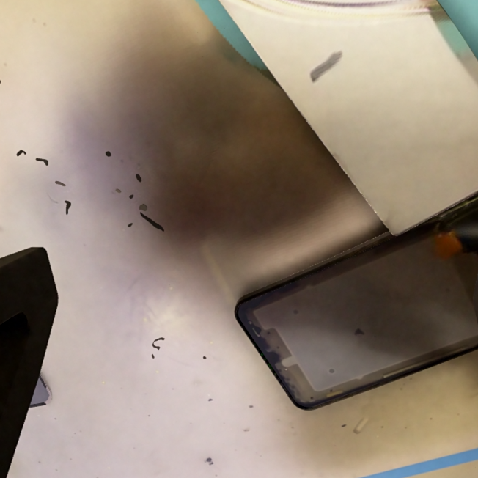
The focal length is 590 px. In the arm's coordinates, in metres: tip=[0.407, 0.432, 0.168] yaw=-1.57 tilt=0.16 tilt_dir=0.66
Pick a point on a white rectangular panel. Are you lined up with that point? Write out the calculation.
White rectangular panel: at (350, 12)
Where the gripper would land: (310, 109)
Error right in the image ≈ 0.015 m
Error up in the image ≈ 0.040 m
Image right, in the arm's axes = (cos(yaw), sin(yaw)) = (cos(-1.57), sin(-1.57)) = (0.001, -1.000)
Image up, in the arm's axes = (-sin(yaw), cos(yaw)) = (1.000, 0.001)
Move = error right × image right + error up × image up = 0.015 × (0.001, -1.000) + 0.040 × (1.000, 0.001) = (0.040, -0.015) m
New position = tip + move = (0.407, 0.432) + (0.040, -0.015) = (0.447, 0.417) m
Distance to move = √(0.040² + (-0.015)²) = 0.043 m
Lined up (within 0.02 m)? 0.043 ≥ 0.02, so no
